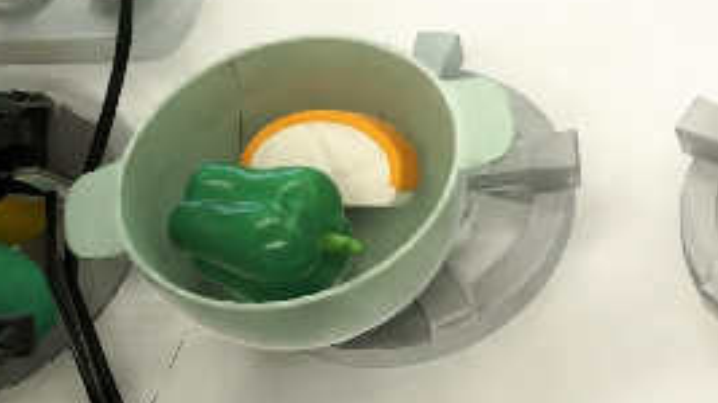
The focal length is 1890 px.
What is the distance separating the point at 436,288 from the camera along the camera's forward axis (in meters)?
0.652

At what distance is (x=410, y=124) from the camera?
67.5 centimetres

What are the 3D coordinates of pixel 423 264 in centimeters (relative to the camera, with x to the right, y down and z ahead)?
(2.1, 2.1, 61.5)

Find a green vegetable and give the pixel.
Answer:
(232, 210)

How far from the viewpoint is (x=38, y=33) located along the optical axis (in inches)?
31.24

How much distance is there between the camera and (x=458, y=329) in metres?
0.648

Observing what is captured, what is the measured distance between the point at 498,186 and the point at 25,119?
0.170 metres

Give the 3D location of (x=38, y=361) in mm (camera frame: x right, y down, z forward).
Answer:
(-118, 59, 707)

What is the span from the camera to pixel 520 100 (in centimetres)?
71.3

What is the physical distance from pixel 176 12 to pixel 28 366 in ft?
0.542

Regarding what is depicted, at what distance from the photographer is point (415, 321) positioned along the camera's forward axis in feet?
2.180

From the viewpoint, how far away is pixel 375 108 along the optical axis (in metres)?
0.682

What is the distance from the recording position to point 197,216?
64.3cm
